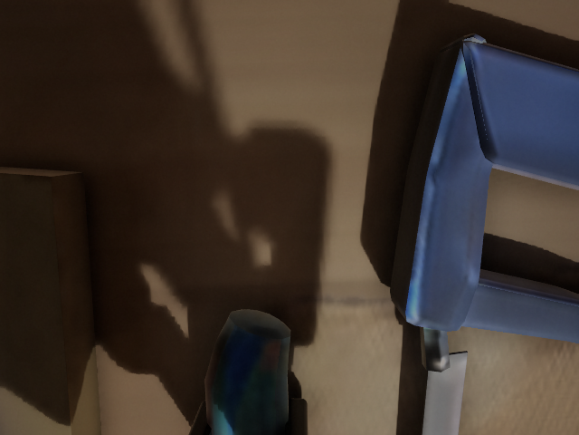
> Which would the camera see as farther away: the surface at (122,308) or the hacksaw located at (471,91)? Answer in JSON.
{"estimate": "surface at (122,308)"}
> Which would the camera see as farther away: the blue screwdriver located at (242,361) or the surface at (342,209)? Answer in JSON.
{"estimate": "surface at (342,209)"}
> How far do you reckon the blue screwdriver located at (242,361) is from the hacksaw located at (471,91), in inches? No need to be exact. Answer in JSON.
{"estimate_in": 4}
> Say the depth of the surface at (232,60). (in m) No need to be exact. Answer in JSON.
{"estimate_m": 0.14}
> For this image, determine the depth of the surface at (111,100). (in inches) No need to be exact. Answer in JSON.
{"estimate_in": 6}
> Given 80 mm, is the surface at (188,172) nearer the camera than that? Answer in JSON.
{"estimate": false}
